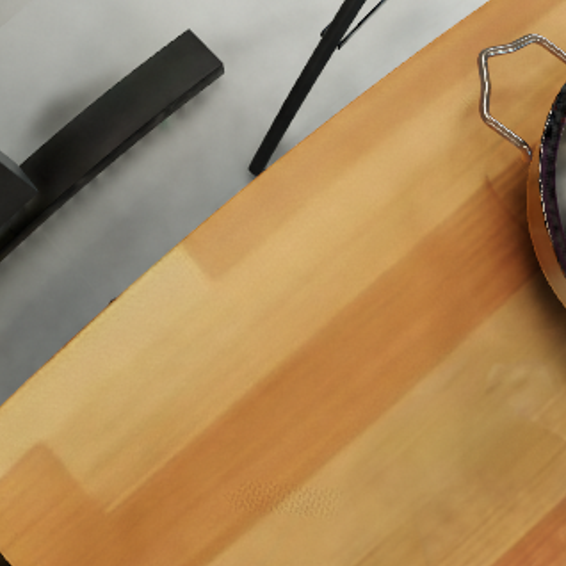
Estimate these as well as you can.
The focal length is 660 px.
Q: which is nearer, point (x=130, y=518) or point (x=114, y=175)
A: Point (x=130, y=518).
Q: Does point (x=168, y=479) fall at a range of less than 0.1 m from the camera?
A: No.
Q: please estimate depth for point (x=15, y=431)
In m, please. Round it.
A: ~0.18 m.
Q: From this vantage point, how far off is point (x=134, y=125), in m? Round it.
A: ~0.75 m.
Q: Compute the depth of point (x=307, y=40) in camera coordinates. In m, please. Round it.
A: ~0.81 m.
